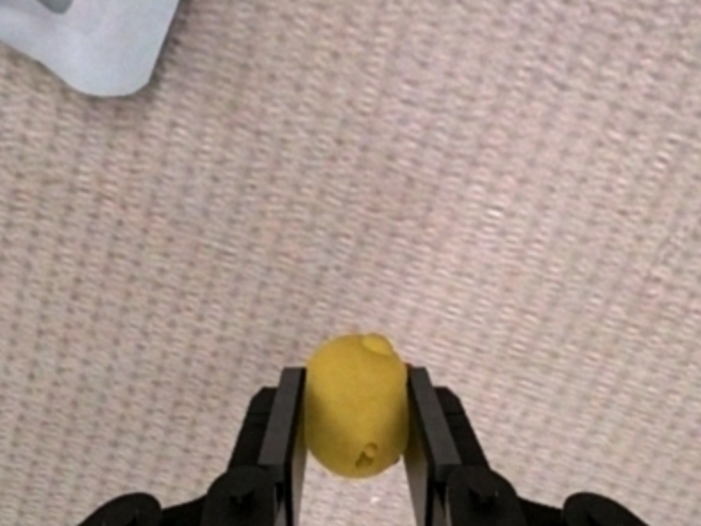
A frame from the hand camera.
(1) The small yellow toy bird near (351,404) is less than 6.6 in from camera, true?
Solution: yes
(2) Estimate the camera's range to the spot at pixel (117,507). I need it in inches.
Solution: approx. 3.0 in
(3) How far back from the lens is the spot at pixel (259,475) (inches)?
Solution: approx. 3.4 in
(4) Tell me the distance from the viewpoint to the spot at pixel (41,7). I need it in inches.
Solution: approx. 5.2 in
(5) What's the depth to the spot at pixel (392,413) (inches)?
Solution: approx. 4.2 in
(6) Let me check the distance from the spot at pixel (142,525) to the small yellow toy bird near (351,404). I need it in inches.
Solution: approx. 1.8 in
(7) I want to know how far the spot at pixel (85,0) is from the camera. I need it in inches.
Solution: approx. 5.3 in
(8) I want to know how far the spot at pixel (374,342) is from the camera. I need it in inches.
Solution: approx. 4.6 in
